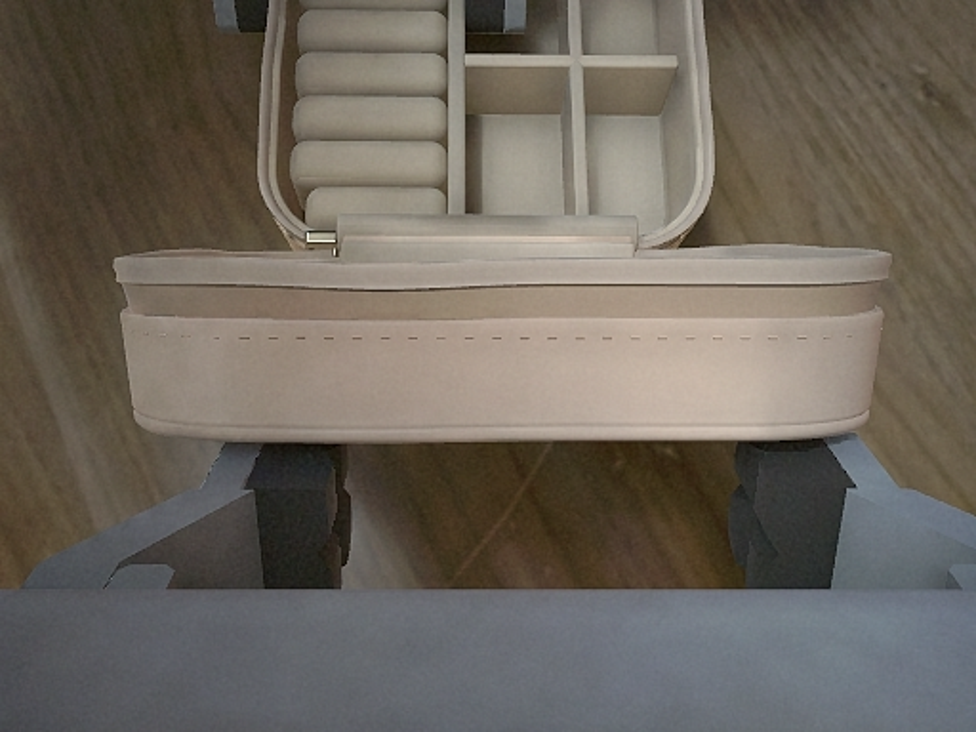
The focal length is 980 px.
### How much do I need to move up or down, in my own frame, to center the gripper on the spot at pixel (599, 147)?
A: down by 21 mm B: up by 21 mm
B

### Please say if the spot at pixel (599, 147) is on the left or right of the tool.
A: left B: right
B

### what's the side-to-side gap from the fingers to the spot at pixel (269, 29)
A: right by 57 mm B: left by 57 mm
B

